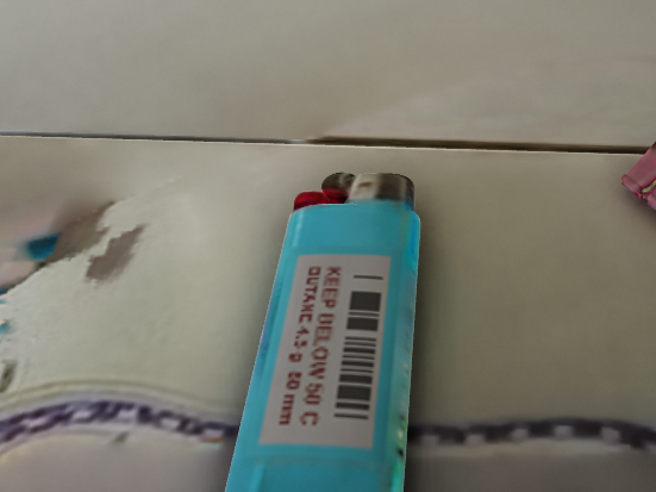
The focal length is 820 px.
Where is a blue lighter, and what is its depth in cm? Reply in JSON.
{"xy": [283, 462], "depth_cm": 11.9}
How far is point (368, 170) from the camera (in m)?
0.18
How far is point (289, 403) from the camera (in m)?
0.13
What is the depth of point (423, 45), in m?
0.22
